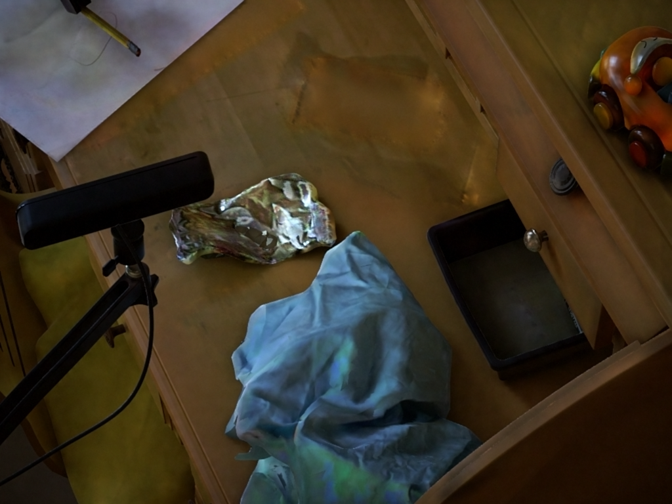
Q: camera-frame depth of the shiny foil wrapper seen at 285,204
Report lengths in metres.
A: approx. 2.32 m
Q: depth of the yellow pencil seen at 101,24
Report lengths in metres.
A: approx. 2.42 m
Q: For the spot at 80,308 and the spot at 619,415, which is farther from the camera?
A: the spot at 80,308
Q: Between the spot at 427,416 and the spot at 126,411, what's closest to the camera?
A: the spot at 427,416
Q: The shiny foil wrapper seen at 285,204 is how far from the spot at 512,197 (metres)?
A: approx. 0.28 m
